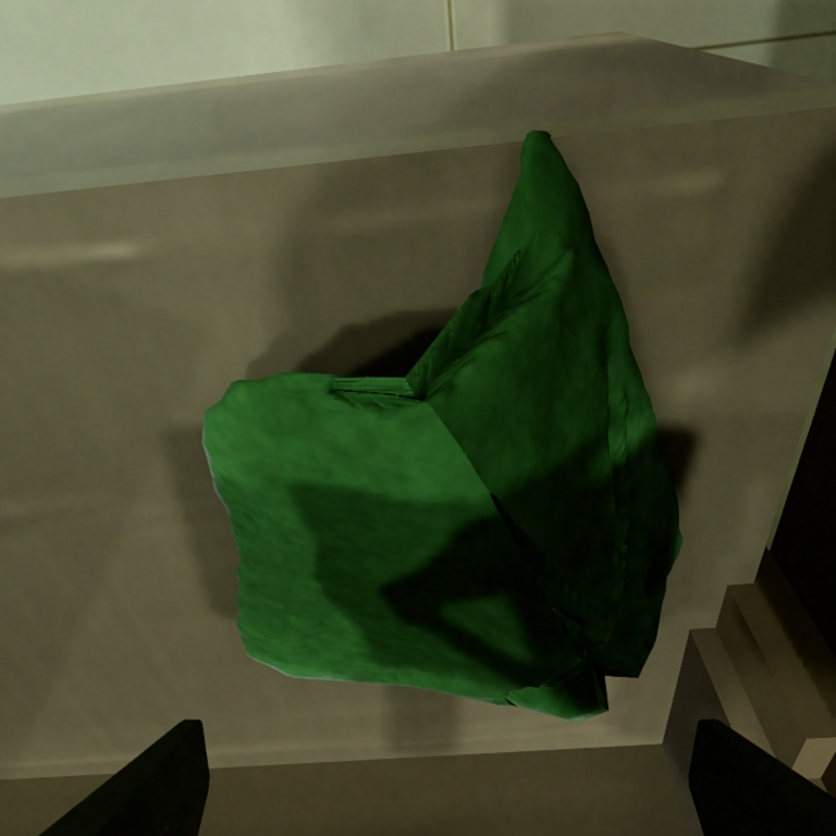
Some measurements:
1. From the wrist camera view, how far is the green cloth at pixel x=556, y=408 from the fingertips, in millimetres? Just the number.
62
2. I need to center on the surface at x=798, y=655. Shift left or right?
right
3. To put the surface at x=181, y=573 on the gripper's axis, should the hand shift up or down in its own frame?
down
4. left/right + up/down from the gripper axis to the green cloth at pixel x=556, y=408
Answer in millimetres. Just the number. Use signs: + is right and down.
21, -50
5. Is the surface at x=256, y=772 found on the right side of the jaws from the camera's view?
nope
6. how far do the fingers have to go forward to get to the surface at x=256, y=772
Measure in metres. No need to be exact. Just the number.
0.11
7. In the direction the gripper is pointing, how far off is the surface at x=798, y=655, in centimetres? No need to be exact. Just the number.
6
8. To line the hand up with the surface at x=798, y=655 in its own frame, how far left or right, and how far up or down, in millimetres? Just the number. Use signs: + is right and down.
99, 30
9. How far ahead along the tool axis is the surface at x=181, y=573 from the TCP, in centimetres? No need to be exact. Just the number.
8
